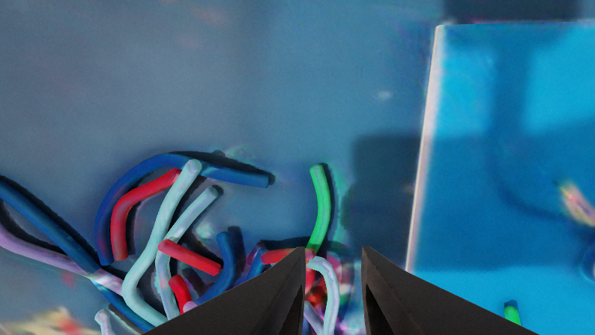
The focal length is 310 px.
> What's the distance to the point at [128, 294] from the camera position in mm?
I'd say 165 mm.
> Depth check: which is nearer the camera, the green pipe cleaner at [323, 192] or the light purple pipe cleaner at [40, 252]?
Should be the green pipe cleaner.
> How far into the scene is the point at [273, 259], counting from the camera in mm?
The depth is 147 mm.
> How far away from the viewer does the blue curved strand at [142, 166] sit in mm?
147 mm from the camera.
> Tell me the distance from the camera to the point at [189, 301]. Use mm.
The point at [189, 301] sits about 159 mm away.
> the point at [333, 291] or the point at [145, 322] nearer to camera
Going with the point at [333, 291].
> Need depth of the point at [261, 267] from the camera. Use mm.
It's 152 mm away.
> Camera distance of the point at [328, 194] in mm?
Roughly 142 mm from the viewpoint.
